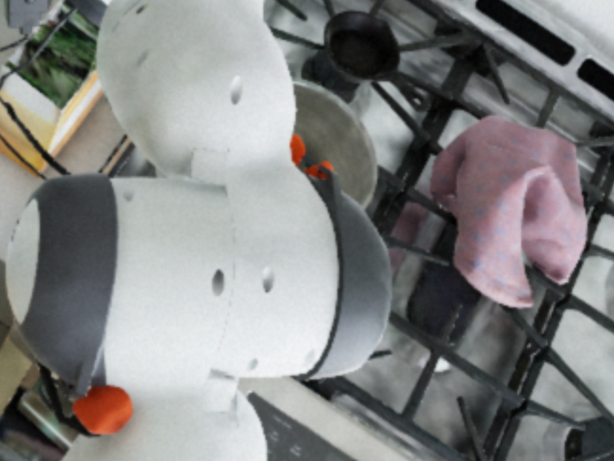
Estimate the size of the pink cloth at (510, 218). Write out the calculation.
Real size: about 22.7 cm
Endpoints: (494, 116), (524, 307)
Size in the image = sqrt((524 - 494)^2 + (307 - 116)^2) = 193 px
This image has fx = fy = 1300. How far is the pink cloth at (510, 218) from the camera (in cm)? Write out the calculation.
Depth = focal length * real size / size in the image = 1300 * 22.7 / 193 = 152.9 cm
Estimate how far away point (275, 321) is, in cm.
70.0
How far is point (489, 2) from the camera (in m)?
1.58
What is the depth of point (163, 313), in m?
0.68
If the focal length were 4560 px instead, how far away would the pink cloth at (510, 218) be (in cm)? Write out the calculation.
Depth = focal length * real size / size in the image = 4560 * 22.7 / 193 = 536.3 cm
